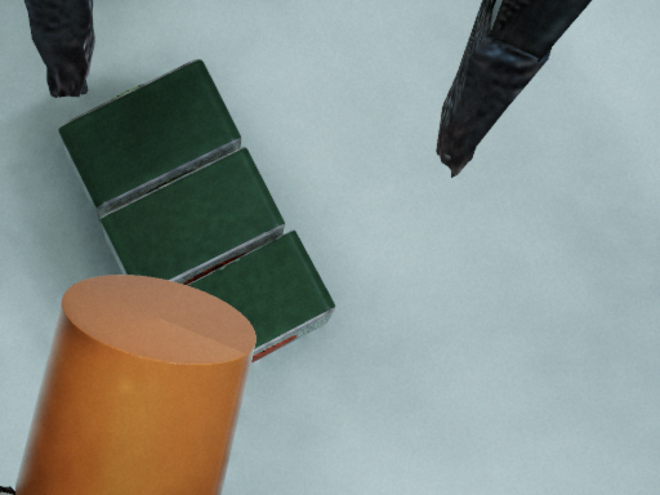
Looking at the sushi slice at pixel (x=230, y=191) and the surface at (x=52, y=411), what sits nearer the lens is the surface at (x=52, y=411).
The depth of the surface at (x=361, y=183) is 59 cm.
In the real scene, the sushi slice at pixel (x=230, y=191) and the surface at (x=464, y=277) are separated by 7 cm, point to point.
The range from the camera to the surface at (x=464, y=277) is 59 cm.
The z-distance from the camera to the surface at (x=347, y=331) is 58 cm.
